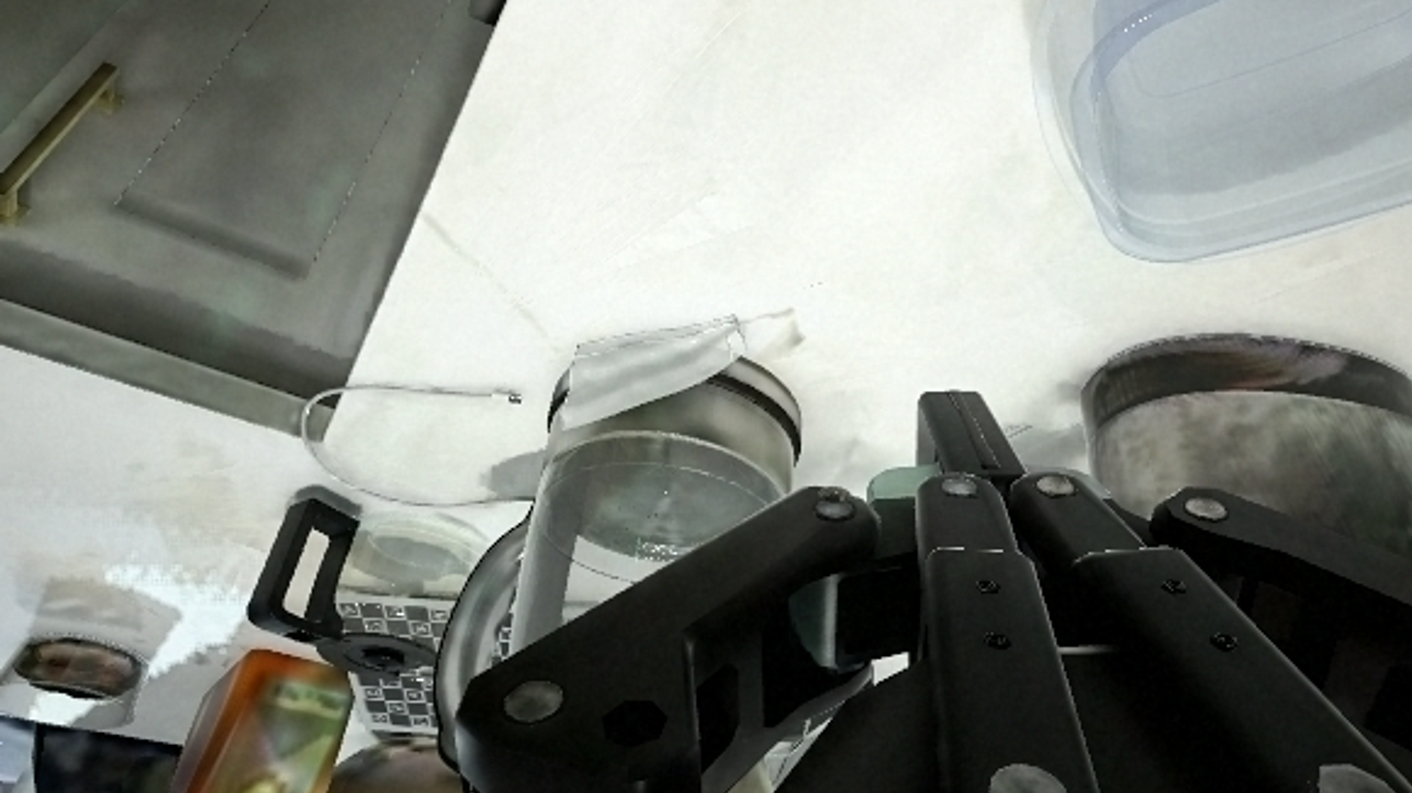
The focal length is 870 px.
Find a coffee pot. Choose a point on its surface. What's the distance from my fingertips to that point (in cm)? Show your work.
Where the fingertips would meet: at (943, 438), depth ≈ 16.7 cm
Coffee pot: at (368, 580), depth ≈ 61.8 cm
Ahead = object depth - fingertip depth = 61.8 - 16.7 = 45.1 cm
Right of the fingertips ≈ -32.2 cm
Down from the fingertips ≈ 13.1 cm
Total distance = √(ahead² + right² + down²) = √(45.1² + (-32.2)² + 13.1²) = 56.9 cm
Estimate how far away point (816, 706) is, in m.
0.115
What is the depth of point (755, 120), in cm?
37.5
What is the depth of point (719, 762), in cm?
10.1
